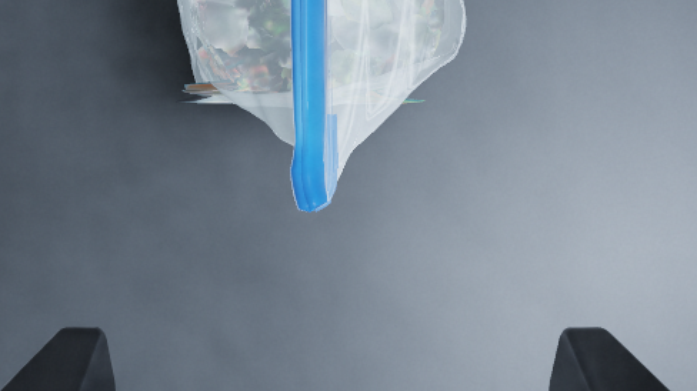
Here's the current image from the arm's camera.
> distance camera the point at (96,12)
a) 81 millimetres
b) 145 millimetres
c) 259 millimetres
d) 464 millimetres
c) 259 millimetres
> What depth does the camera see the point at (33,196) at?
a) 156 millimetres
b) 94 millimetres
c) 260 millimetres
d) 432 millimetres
c) 260 millimetres
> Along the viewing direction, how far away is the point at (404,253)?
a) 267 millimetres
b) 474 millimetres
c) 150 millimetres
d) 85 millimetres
a) 267 millimetres
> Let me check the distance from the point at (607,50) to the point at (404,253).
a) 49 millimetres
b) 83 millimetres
b) 83 millimetres
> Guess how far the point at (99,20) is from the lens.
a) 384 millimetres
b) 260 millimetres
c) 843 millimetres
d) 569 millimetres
b) 260 millimetres
